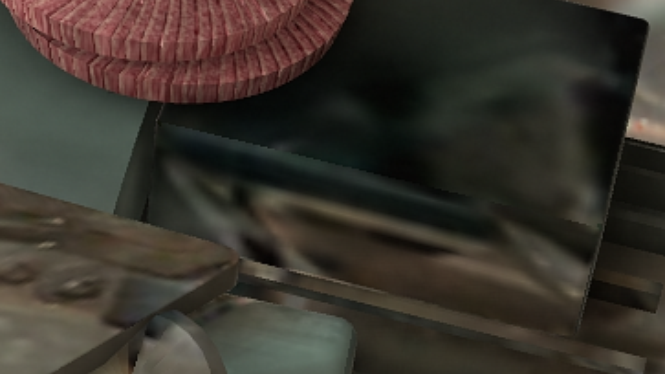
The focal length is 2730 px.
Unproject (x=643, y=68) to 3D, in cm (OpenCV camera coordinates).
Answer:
(13.2, -5.0, 116.1)

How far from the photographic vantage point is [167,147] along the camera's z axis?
0.76 m

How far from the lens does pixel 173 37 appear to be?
2.453ft

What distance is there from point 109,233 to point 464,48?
0.485 feet

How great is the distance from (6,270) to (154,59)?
0.326 feet

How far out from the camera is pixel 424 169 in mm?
751

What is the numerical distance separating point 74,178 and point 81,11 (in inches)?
1.81

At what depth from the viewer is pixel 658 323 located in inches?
30.49

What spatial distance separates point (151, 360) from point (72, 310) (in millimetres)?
23

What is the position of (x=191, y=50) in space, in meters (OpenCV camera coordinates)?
(-0.039, -0.038, 0.751)

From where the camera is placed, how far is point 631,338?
30.39 inches

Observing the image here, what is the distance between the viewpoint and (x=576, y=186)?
75.3 cm

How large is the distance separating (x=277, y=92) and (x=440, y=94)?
0.05 metres

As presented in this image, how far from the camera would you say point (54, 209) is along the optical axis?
694mm

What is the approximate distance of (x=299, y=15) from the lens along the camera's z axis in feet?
2.54

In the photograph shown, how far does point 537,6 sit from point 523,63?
0.03 metres

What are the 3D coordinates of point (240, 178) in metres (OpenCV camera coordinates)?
(-0.026, -0.002, 0.761)

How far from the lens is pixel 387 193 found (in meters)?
0.75
